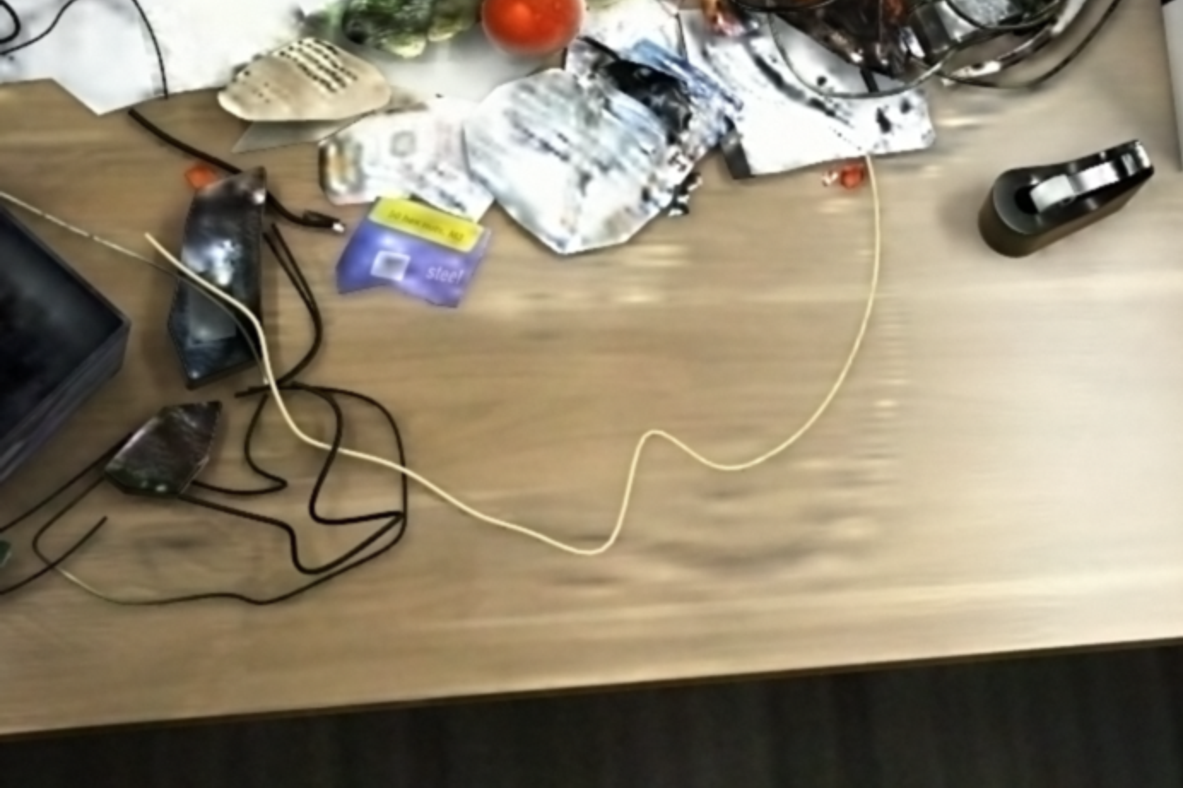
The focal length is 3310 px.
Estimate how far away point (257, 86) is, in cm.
277.1
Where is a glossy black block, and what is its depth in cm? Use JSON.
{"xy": [214, 216], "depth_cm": 271.5}
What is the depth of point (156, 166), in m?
2.751
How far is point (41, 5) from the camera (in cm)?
277.3
